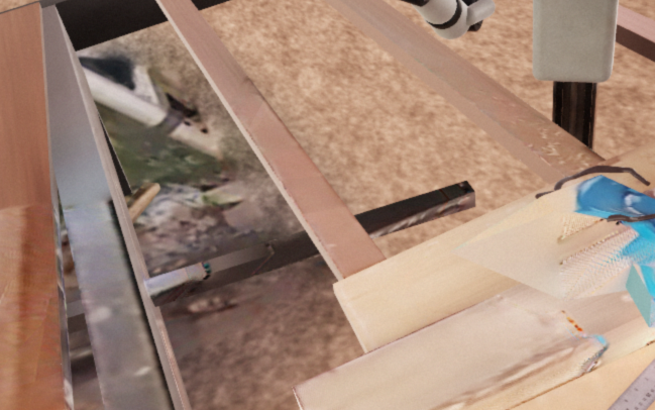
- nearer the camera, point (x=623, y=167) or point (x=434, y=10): point (x=434, y=10)
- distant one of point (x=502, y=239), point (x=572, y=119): point (x=572, y=119)
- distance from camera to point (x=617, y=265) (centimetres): 106.7
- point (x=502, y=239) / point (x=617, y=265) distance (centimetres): 18.1
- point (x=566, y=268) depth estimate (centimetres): 109.7
